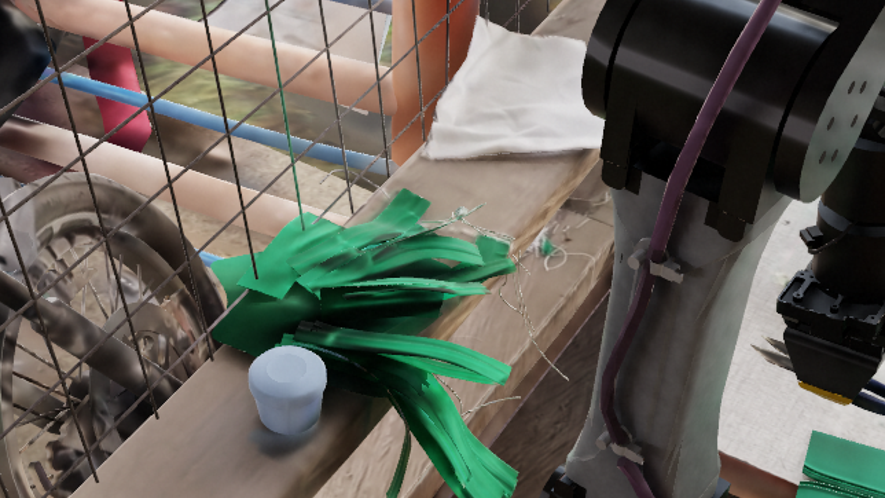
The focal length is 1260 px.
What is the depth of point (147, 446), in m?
0.764
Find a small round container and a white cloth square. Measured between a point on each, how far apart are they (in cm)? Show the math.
Small round container: pixel (304, 380), depth ≈ 75.2 cm
White cloth square: pixel (505, 92), depth ≈ 102.6 cm
Gap across the image ≈ 25.5 cm
Depth gap = 102.6 - 75.2 = 27.4 cm
Total distance = √(gap across the image² + depth gap²) = √(25.5² + 27.4²) = 37.4 cm
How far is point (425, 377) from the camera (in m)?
0.810
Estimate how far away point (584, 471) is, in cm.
59.4
